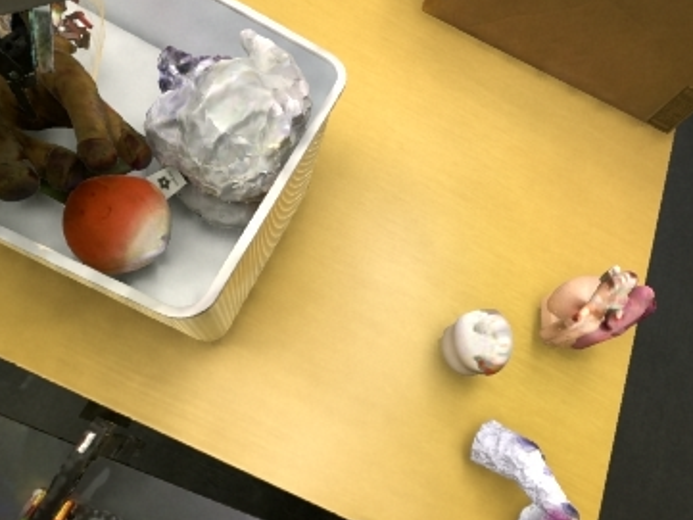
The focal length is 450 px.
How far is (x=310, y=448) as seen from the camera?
452 mm

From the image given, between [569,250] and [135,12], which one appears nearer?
[135,12]

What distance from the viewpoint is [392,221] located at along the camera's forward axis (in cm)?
59.3

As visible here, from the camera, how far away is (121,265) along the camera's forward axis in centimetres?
37.9

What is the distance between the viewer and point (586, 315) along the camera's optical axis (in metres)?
0.472

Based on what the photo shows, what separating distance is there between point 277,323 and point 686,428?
1553mm

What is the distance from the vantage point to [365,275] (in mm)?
552

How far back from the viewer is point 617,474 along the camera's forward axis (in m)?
1.248

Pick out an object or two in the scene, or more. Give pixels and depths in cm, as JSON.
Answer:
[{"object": "whitish rounded toy", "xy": [473, 354], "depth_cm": 45.0}]

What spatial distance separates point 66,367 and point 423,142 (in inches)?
20.24

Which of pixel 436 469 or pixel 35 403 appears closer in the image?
pixel 436 469

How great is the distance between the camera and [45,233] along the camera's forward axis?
1.357 ft

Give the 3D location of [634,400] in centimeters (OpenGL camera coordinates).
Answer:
(94.7, -46.4, -136.9)

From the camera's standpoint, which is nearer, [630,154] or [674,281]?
[630,154]

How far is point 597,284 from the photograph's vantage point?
0.497 m

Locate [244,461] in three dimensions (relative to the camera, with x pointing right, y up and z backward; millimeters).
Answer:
(-101, -206, -436)

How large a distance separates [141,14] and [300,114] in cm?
24.4

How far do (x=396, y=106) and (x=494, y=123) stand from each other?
154 mm
